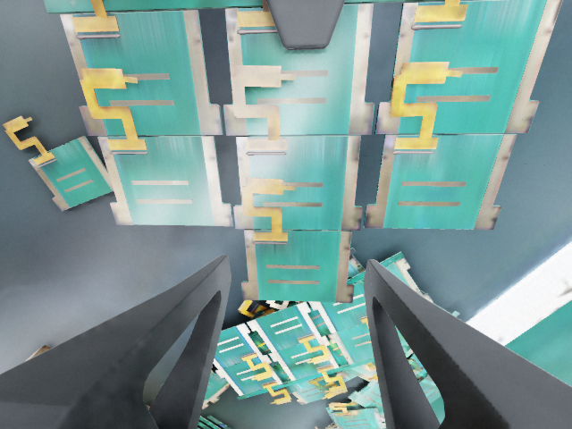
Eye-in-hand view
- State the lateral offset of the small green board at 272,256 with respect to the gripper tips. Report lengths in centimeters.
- left by 1.1 cm
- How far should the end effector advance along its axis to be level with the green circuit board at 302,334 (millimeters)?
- 56 mm
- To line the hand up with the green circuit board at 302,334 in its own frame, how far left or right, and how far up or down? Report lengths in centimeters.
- right by 0.6 cm; down by 12.2 cm
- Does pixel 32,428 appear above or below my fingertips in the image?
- below
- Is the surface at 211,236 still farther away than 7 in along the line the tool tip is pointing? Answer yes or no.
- no
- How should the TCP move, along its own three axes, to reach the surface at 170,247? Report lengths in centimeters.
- left by 10.0 cm; down by 5.3 cm; forward by 7.7 cm
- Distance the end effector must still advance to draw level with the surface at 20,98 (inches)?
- 3.4 in
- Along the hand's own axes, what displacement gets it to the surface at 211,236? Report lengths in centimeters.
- left by 6.7 cm; down by 4.3 cm; forward by 7.9 cm
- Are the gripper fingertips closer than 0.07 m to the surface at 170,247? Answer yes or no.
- no
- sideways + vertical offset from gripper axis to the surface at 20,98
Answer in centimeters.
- left by 17.8 cm; up by 5.3 cm
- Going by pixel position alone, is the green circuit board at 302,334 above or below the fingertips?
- below
